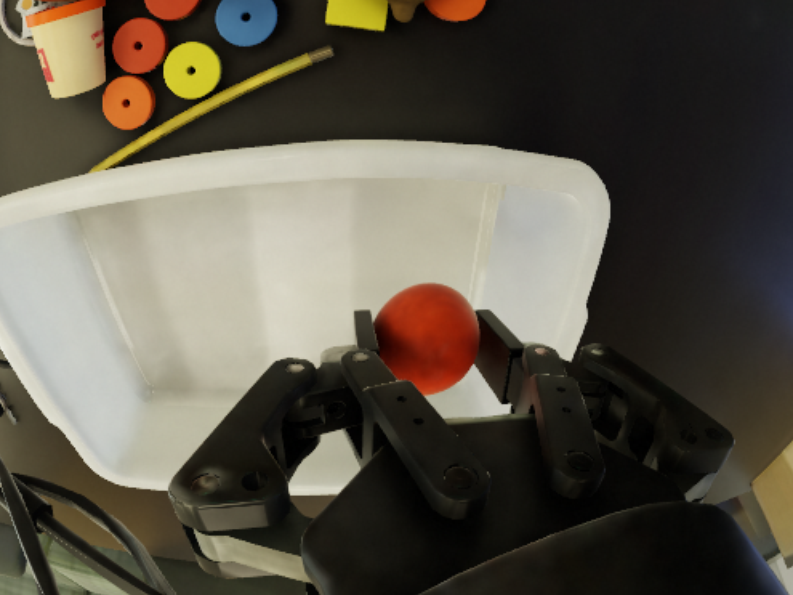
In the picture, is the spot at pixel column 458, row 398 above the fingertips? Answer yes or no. No.
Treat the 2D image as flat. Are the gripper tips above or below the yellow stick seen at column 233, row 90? The gripper tips appear below the yellow stick seen at column 233, row 90 in the 2D image.
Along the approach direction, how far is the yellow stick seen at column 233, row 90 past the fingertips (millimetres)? 106 millimetres along the approach axis.
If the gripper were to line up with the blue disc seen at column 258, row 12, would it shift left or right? The blue disc seen at column 258, row 12? left.
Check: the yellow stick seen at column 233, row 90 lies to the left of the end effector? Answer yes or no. yes
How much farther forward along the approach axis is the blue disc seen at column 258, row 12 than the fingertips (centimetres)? The blue disc seen at column 258, row 12: 9.1 centimetres.
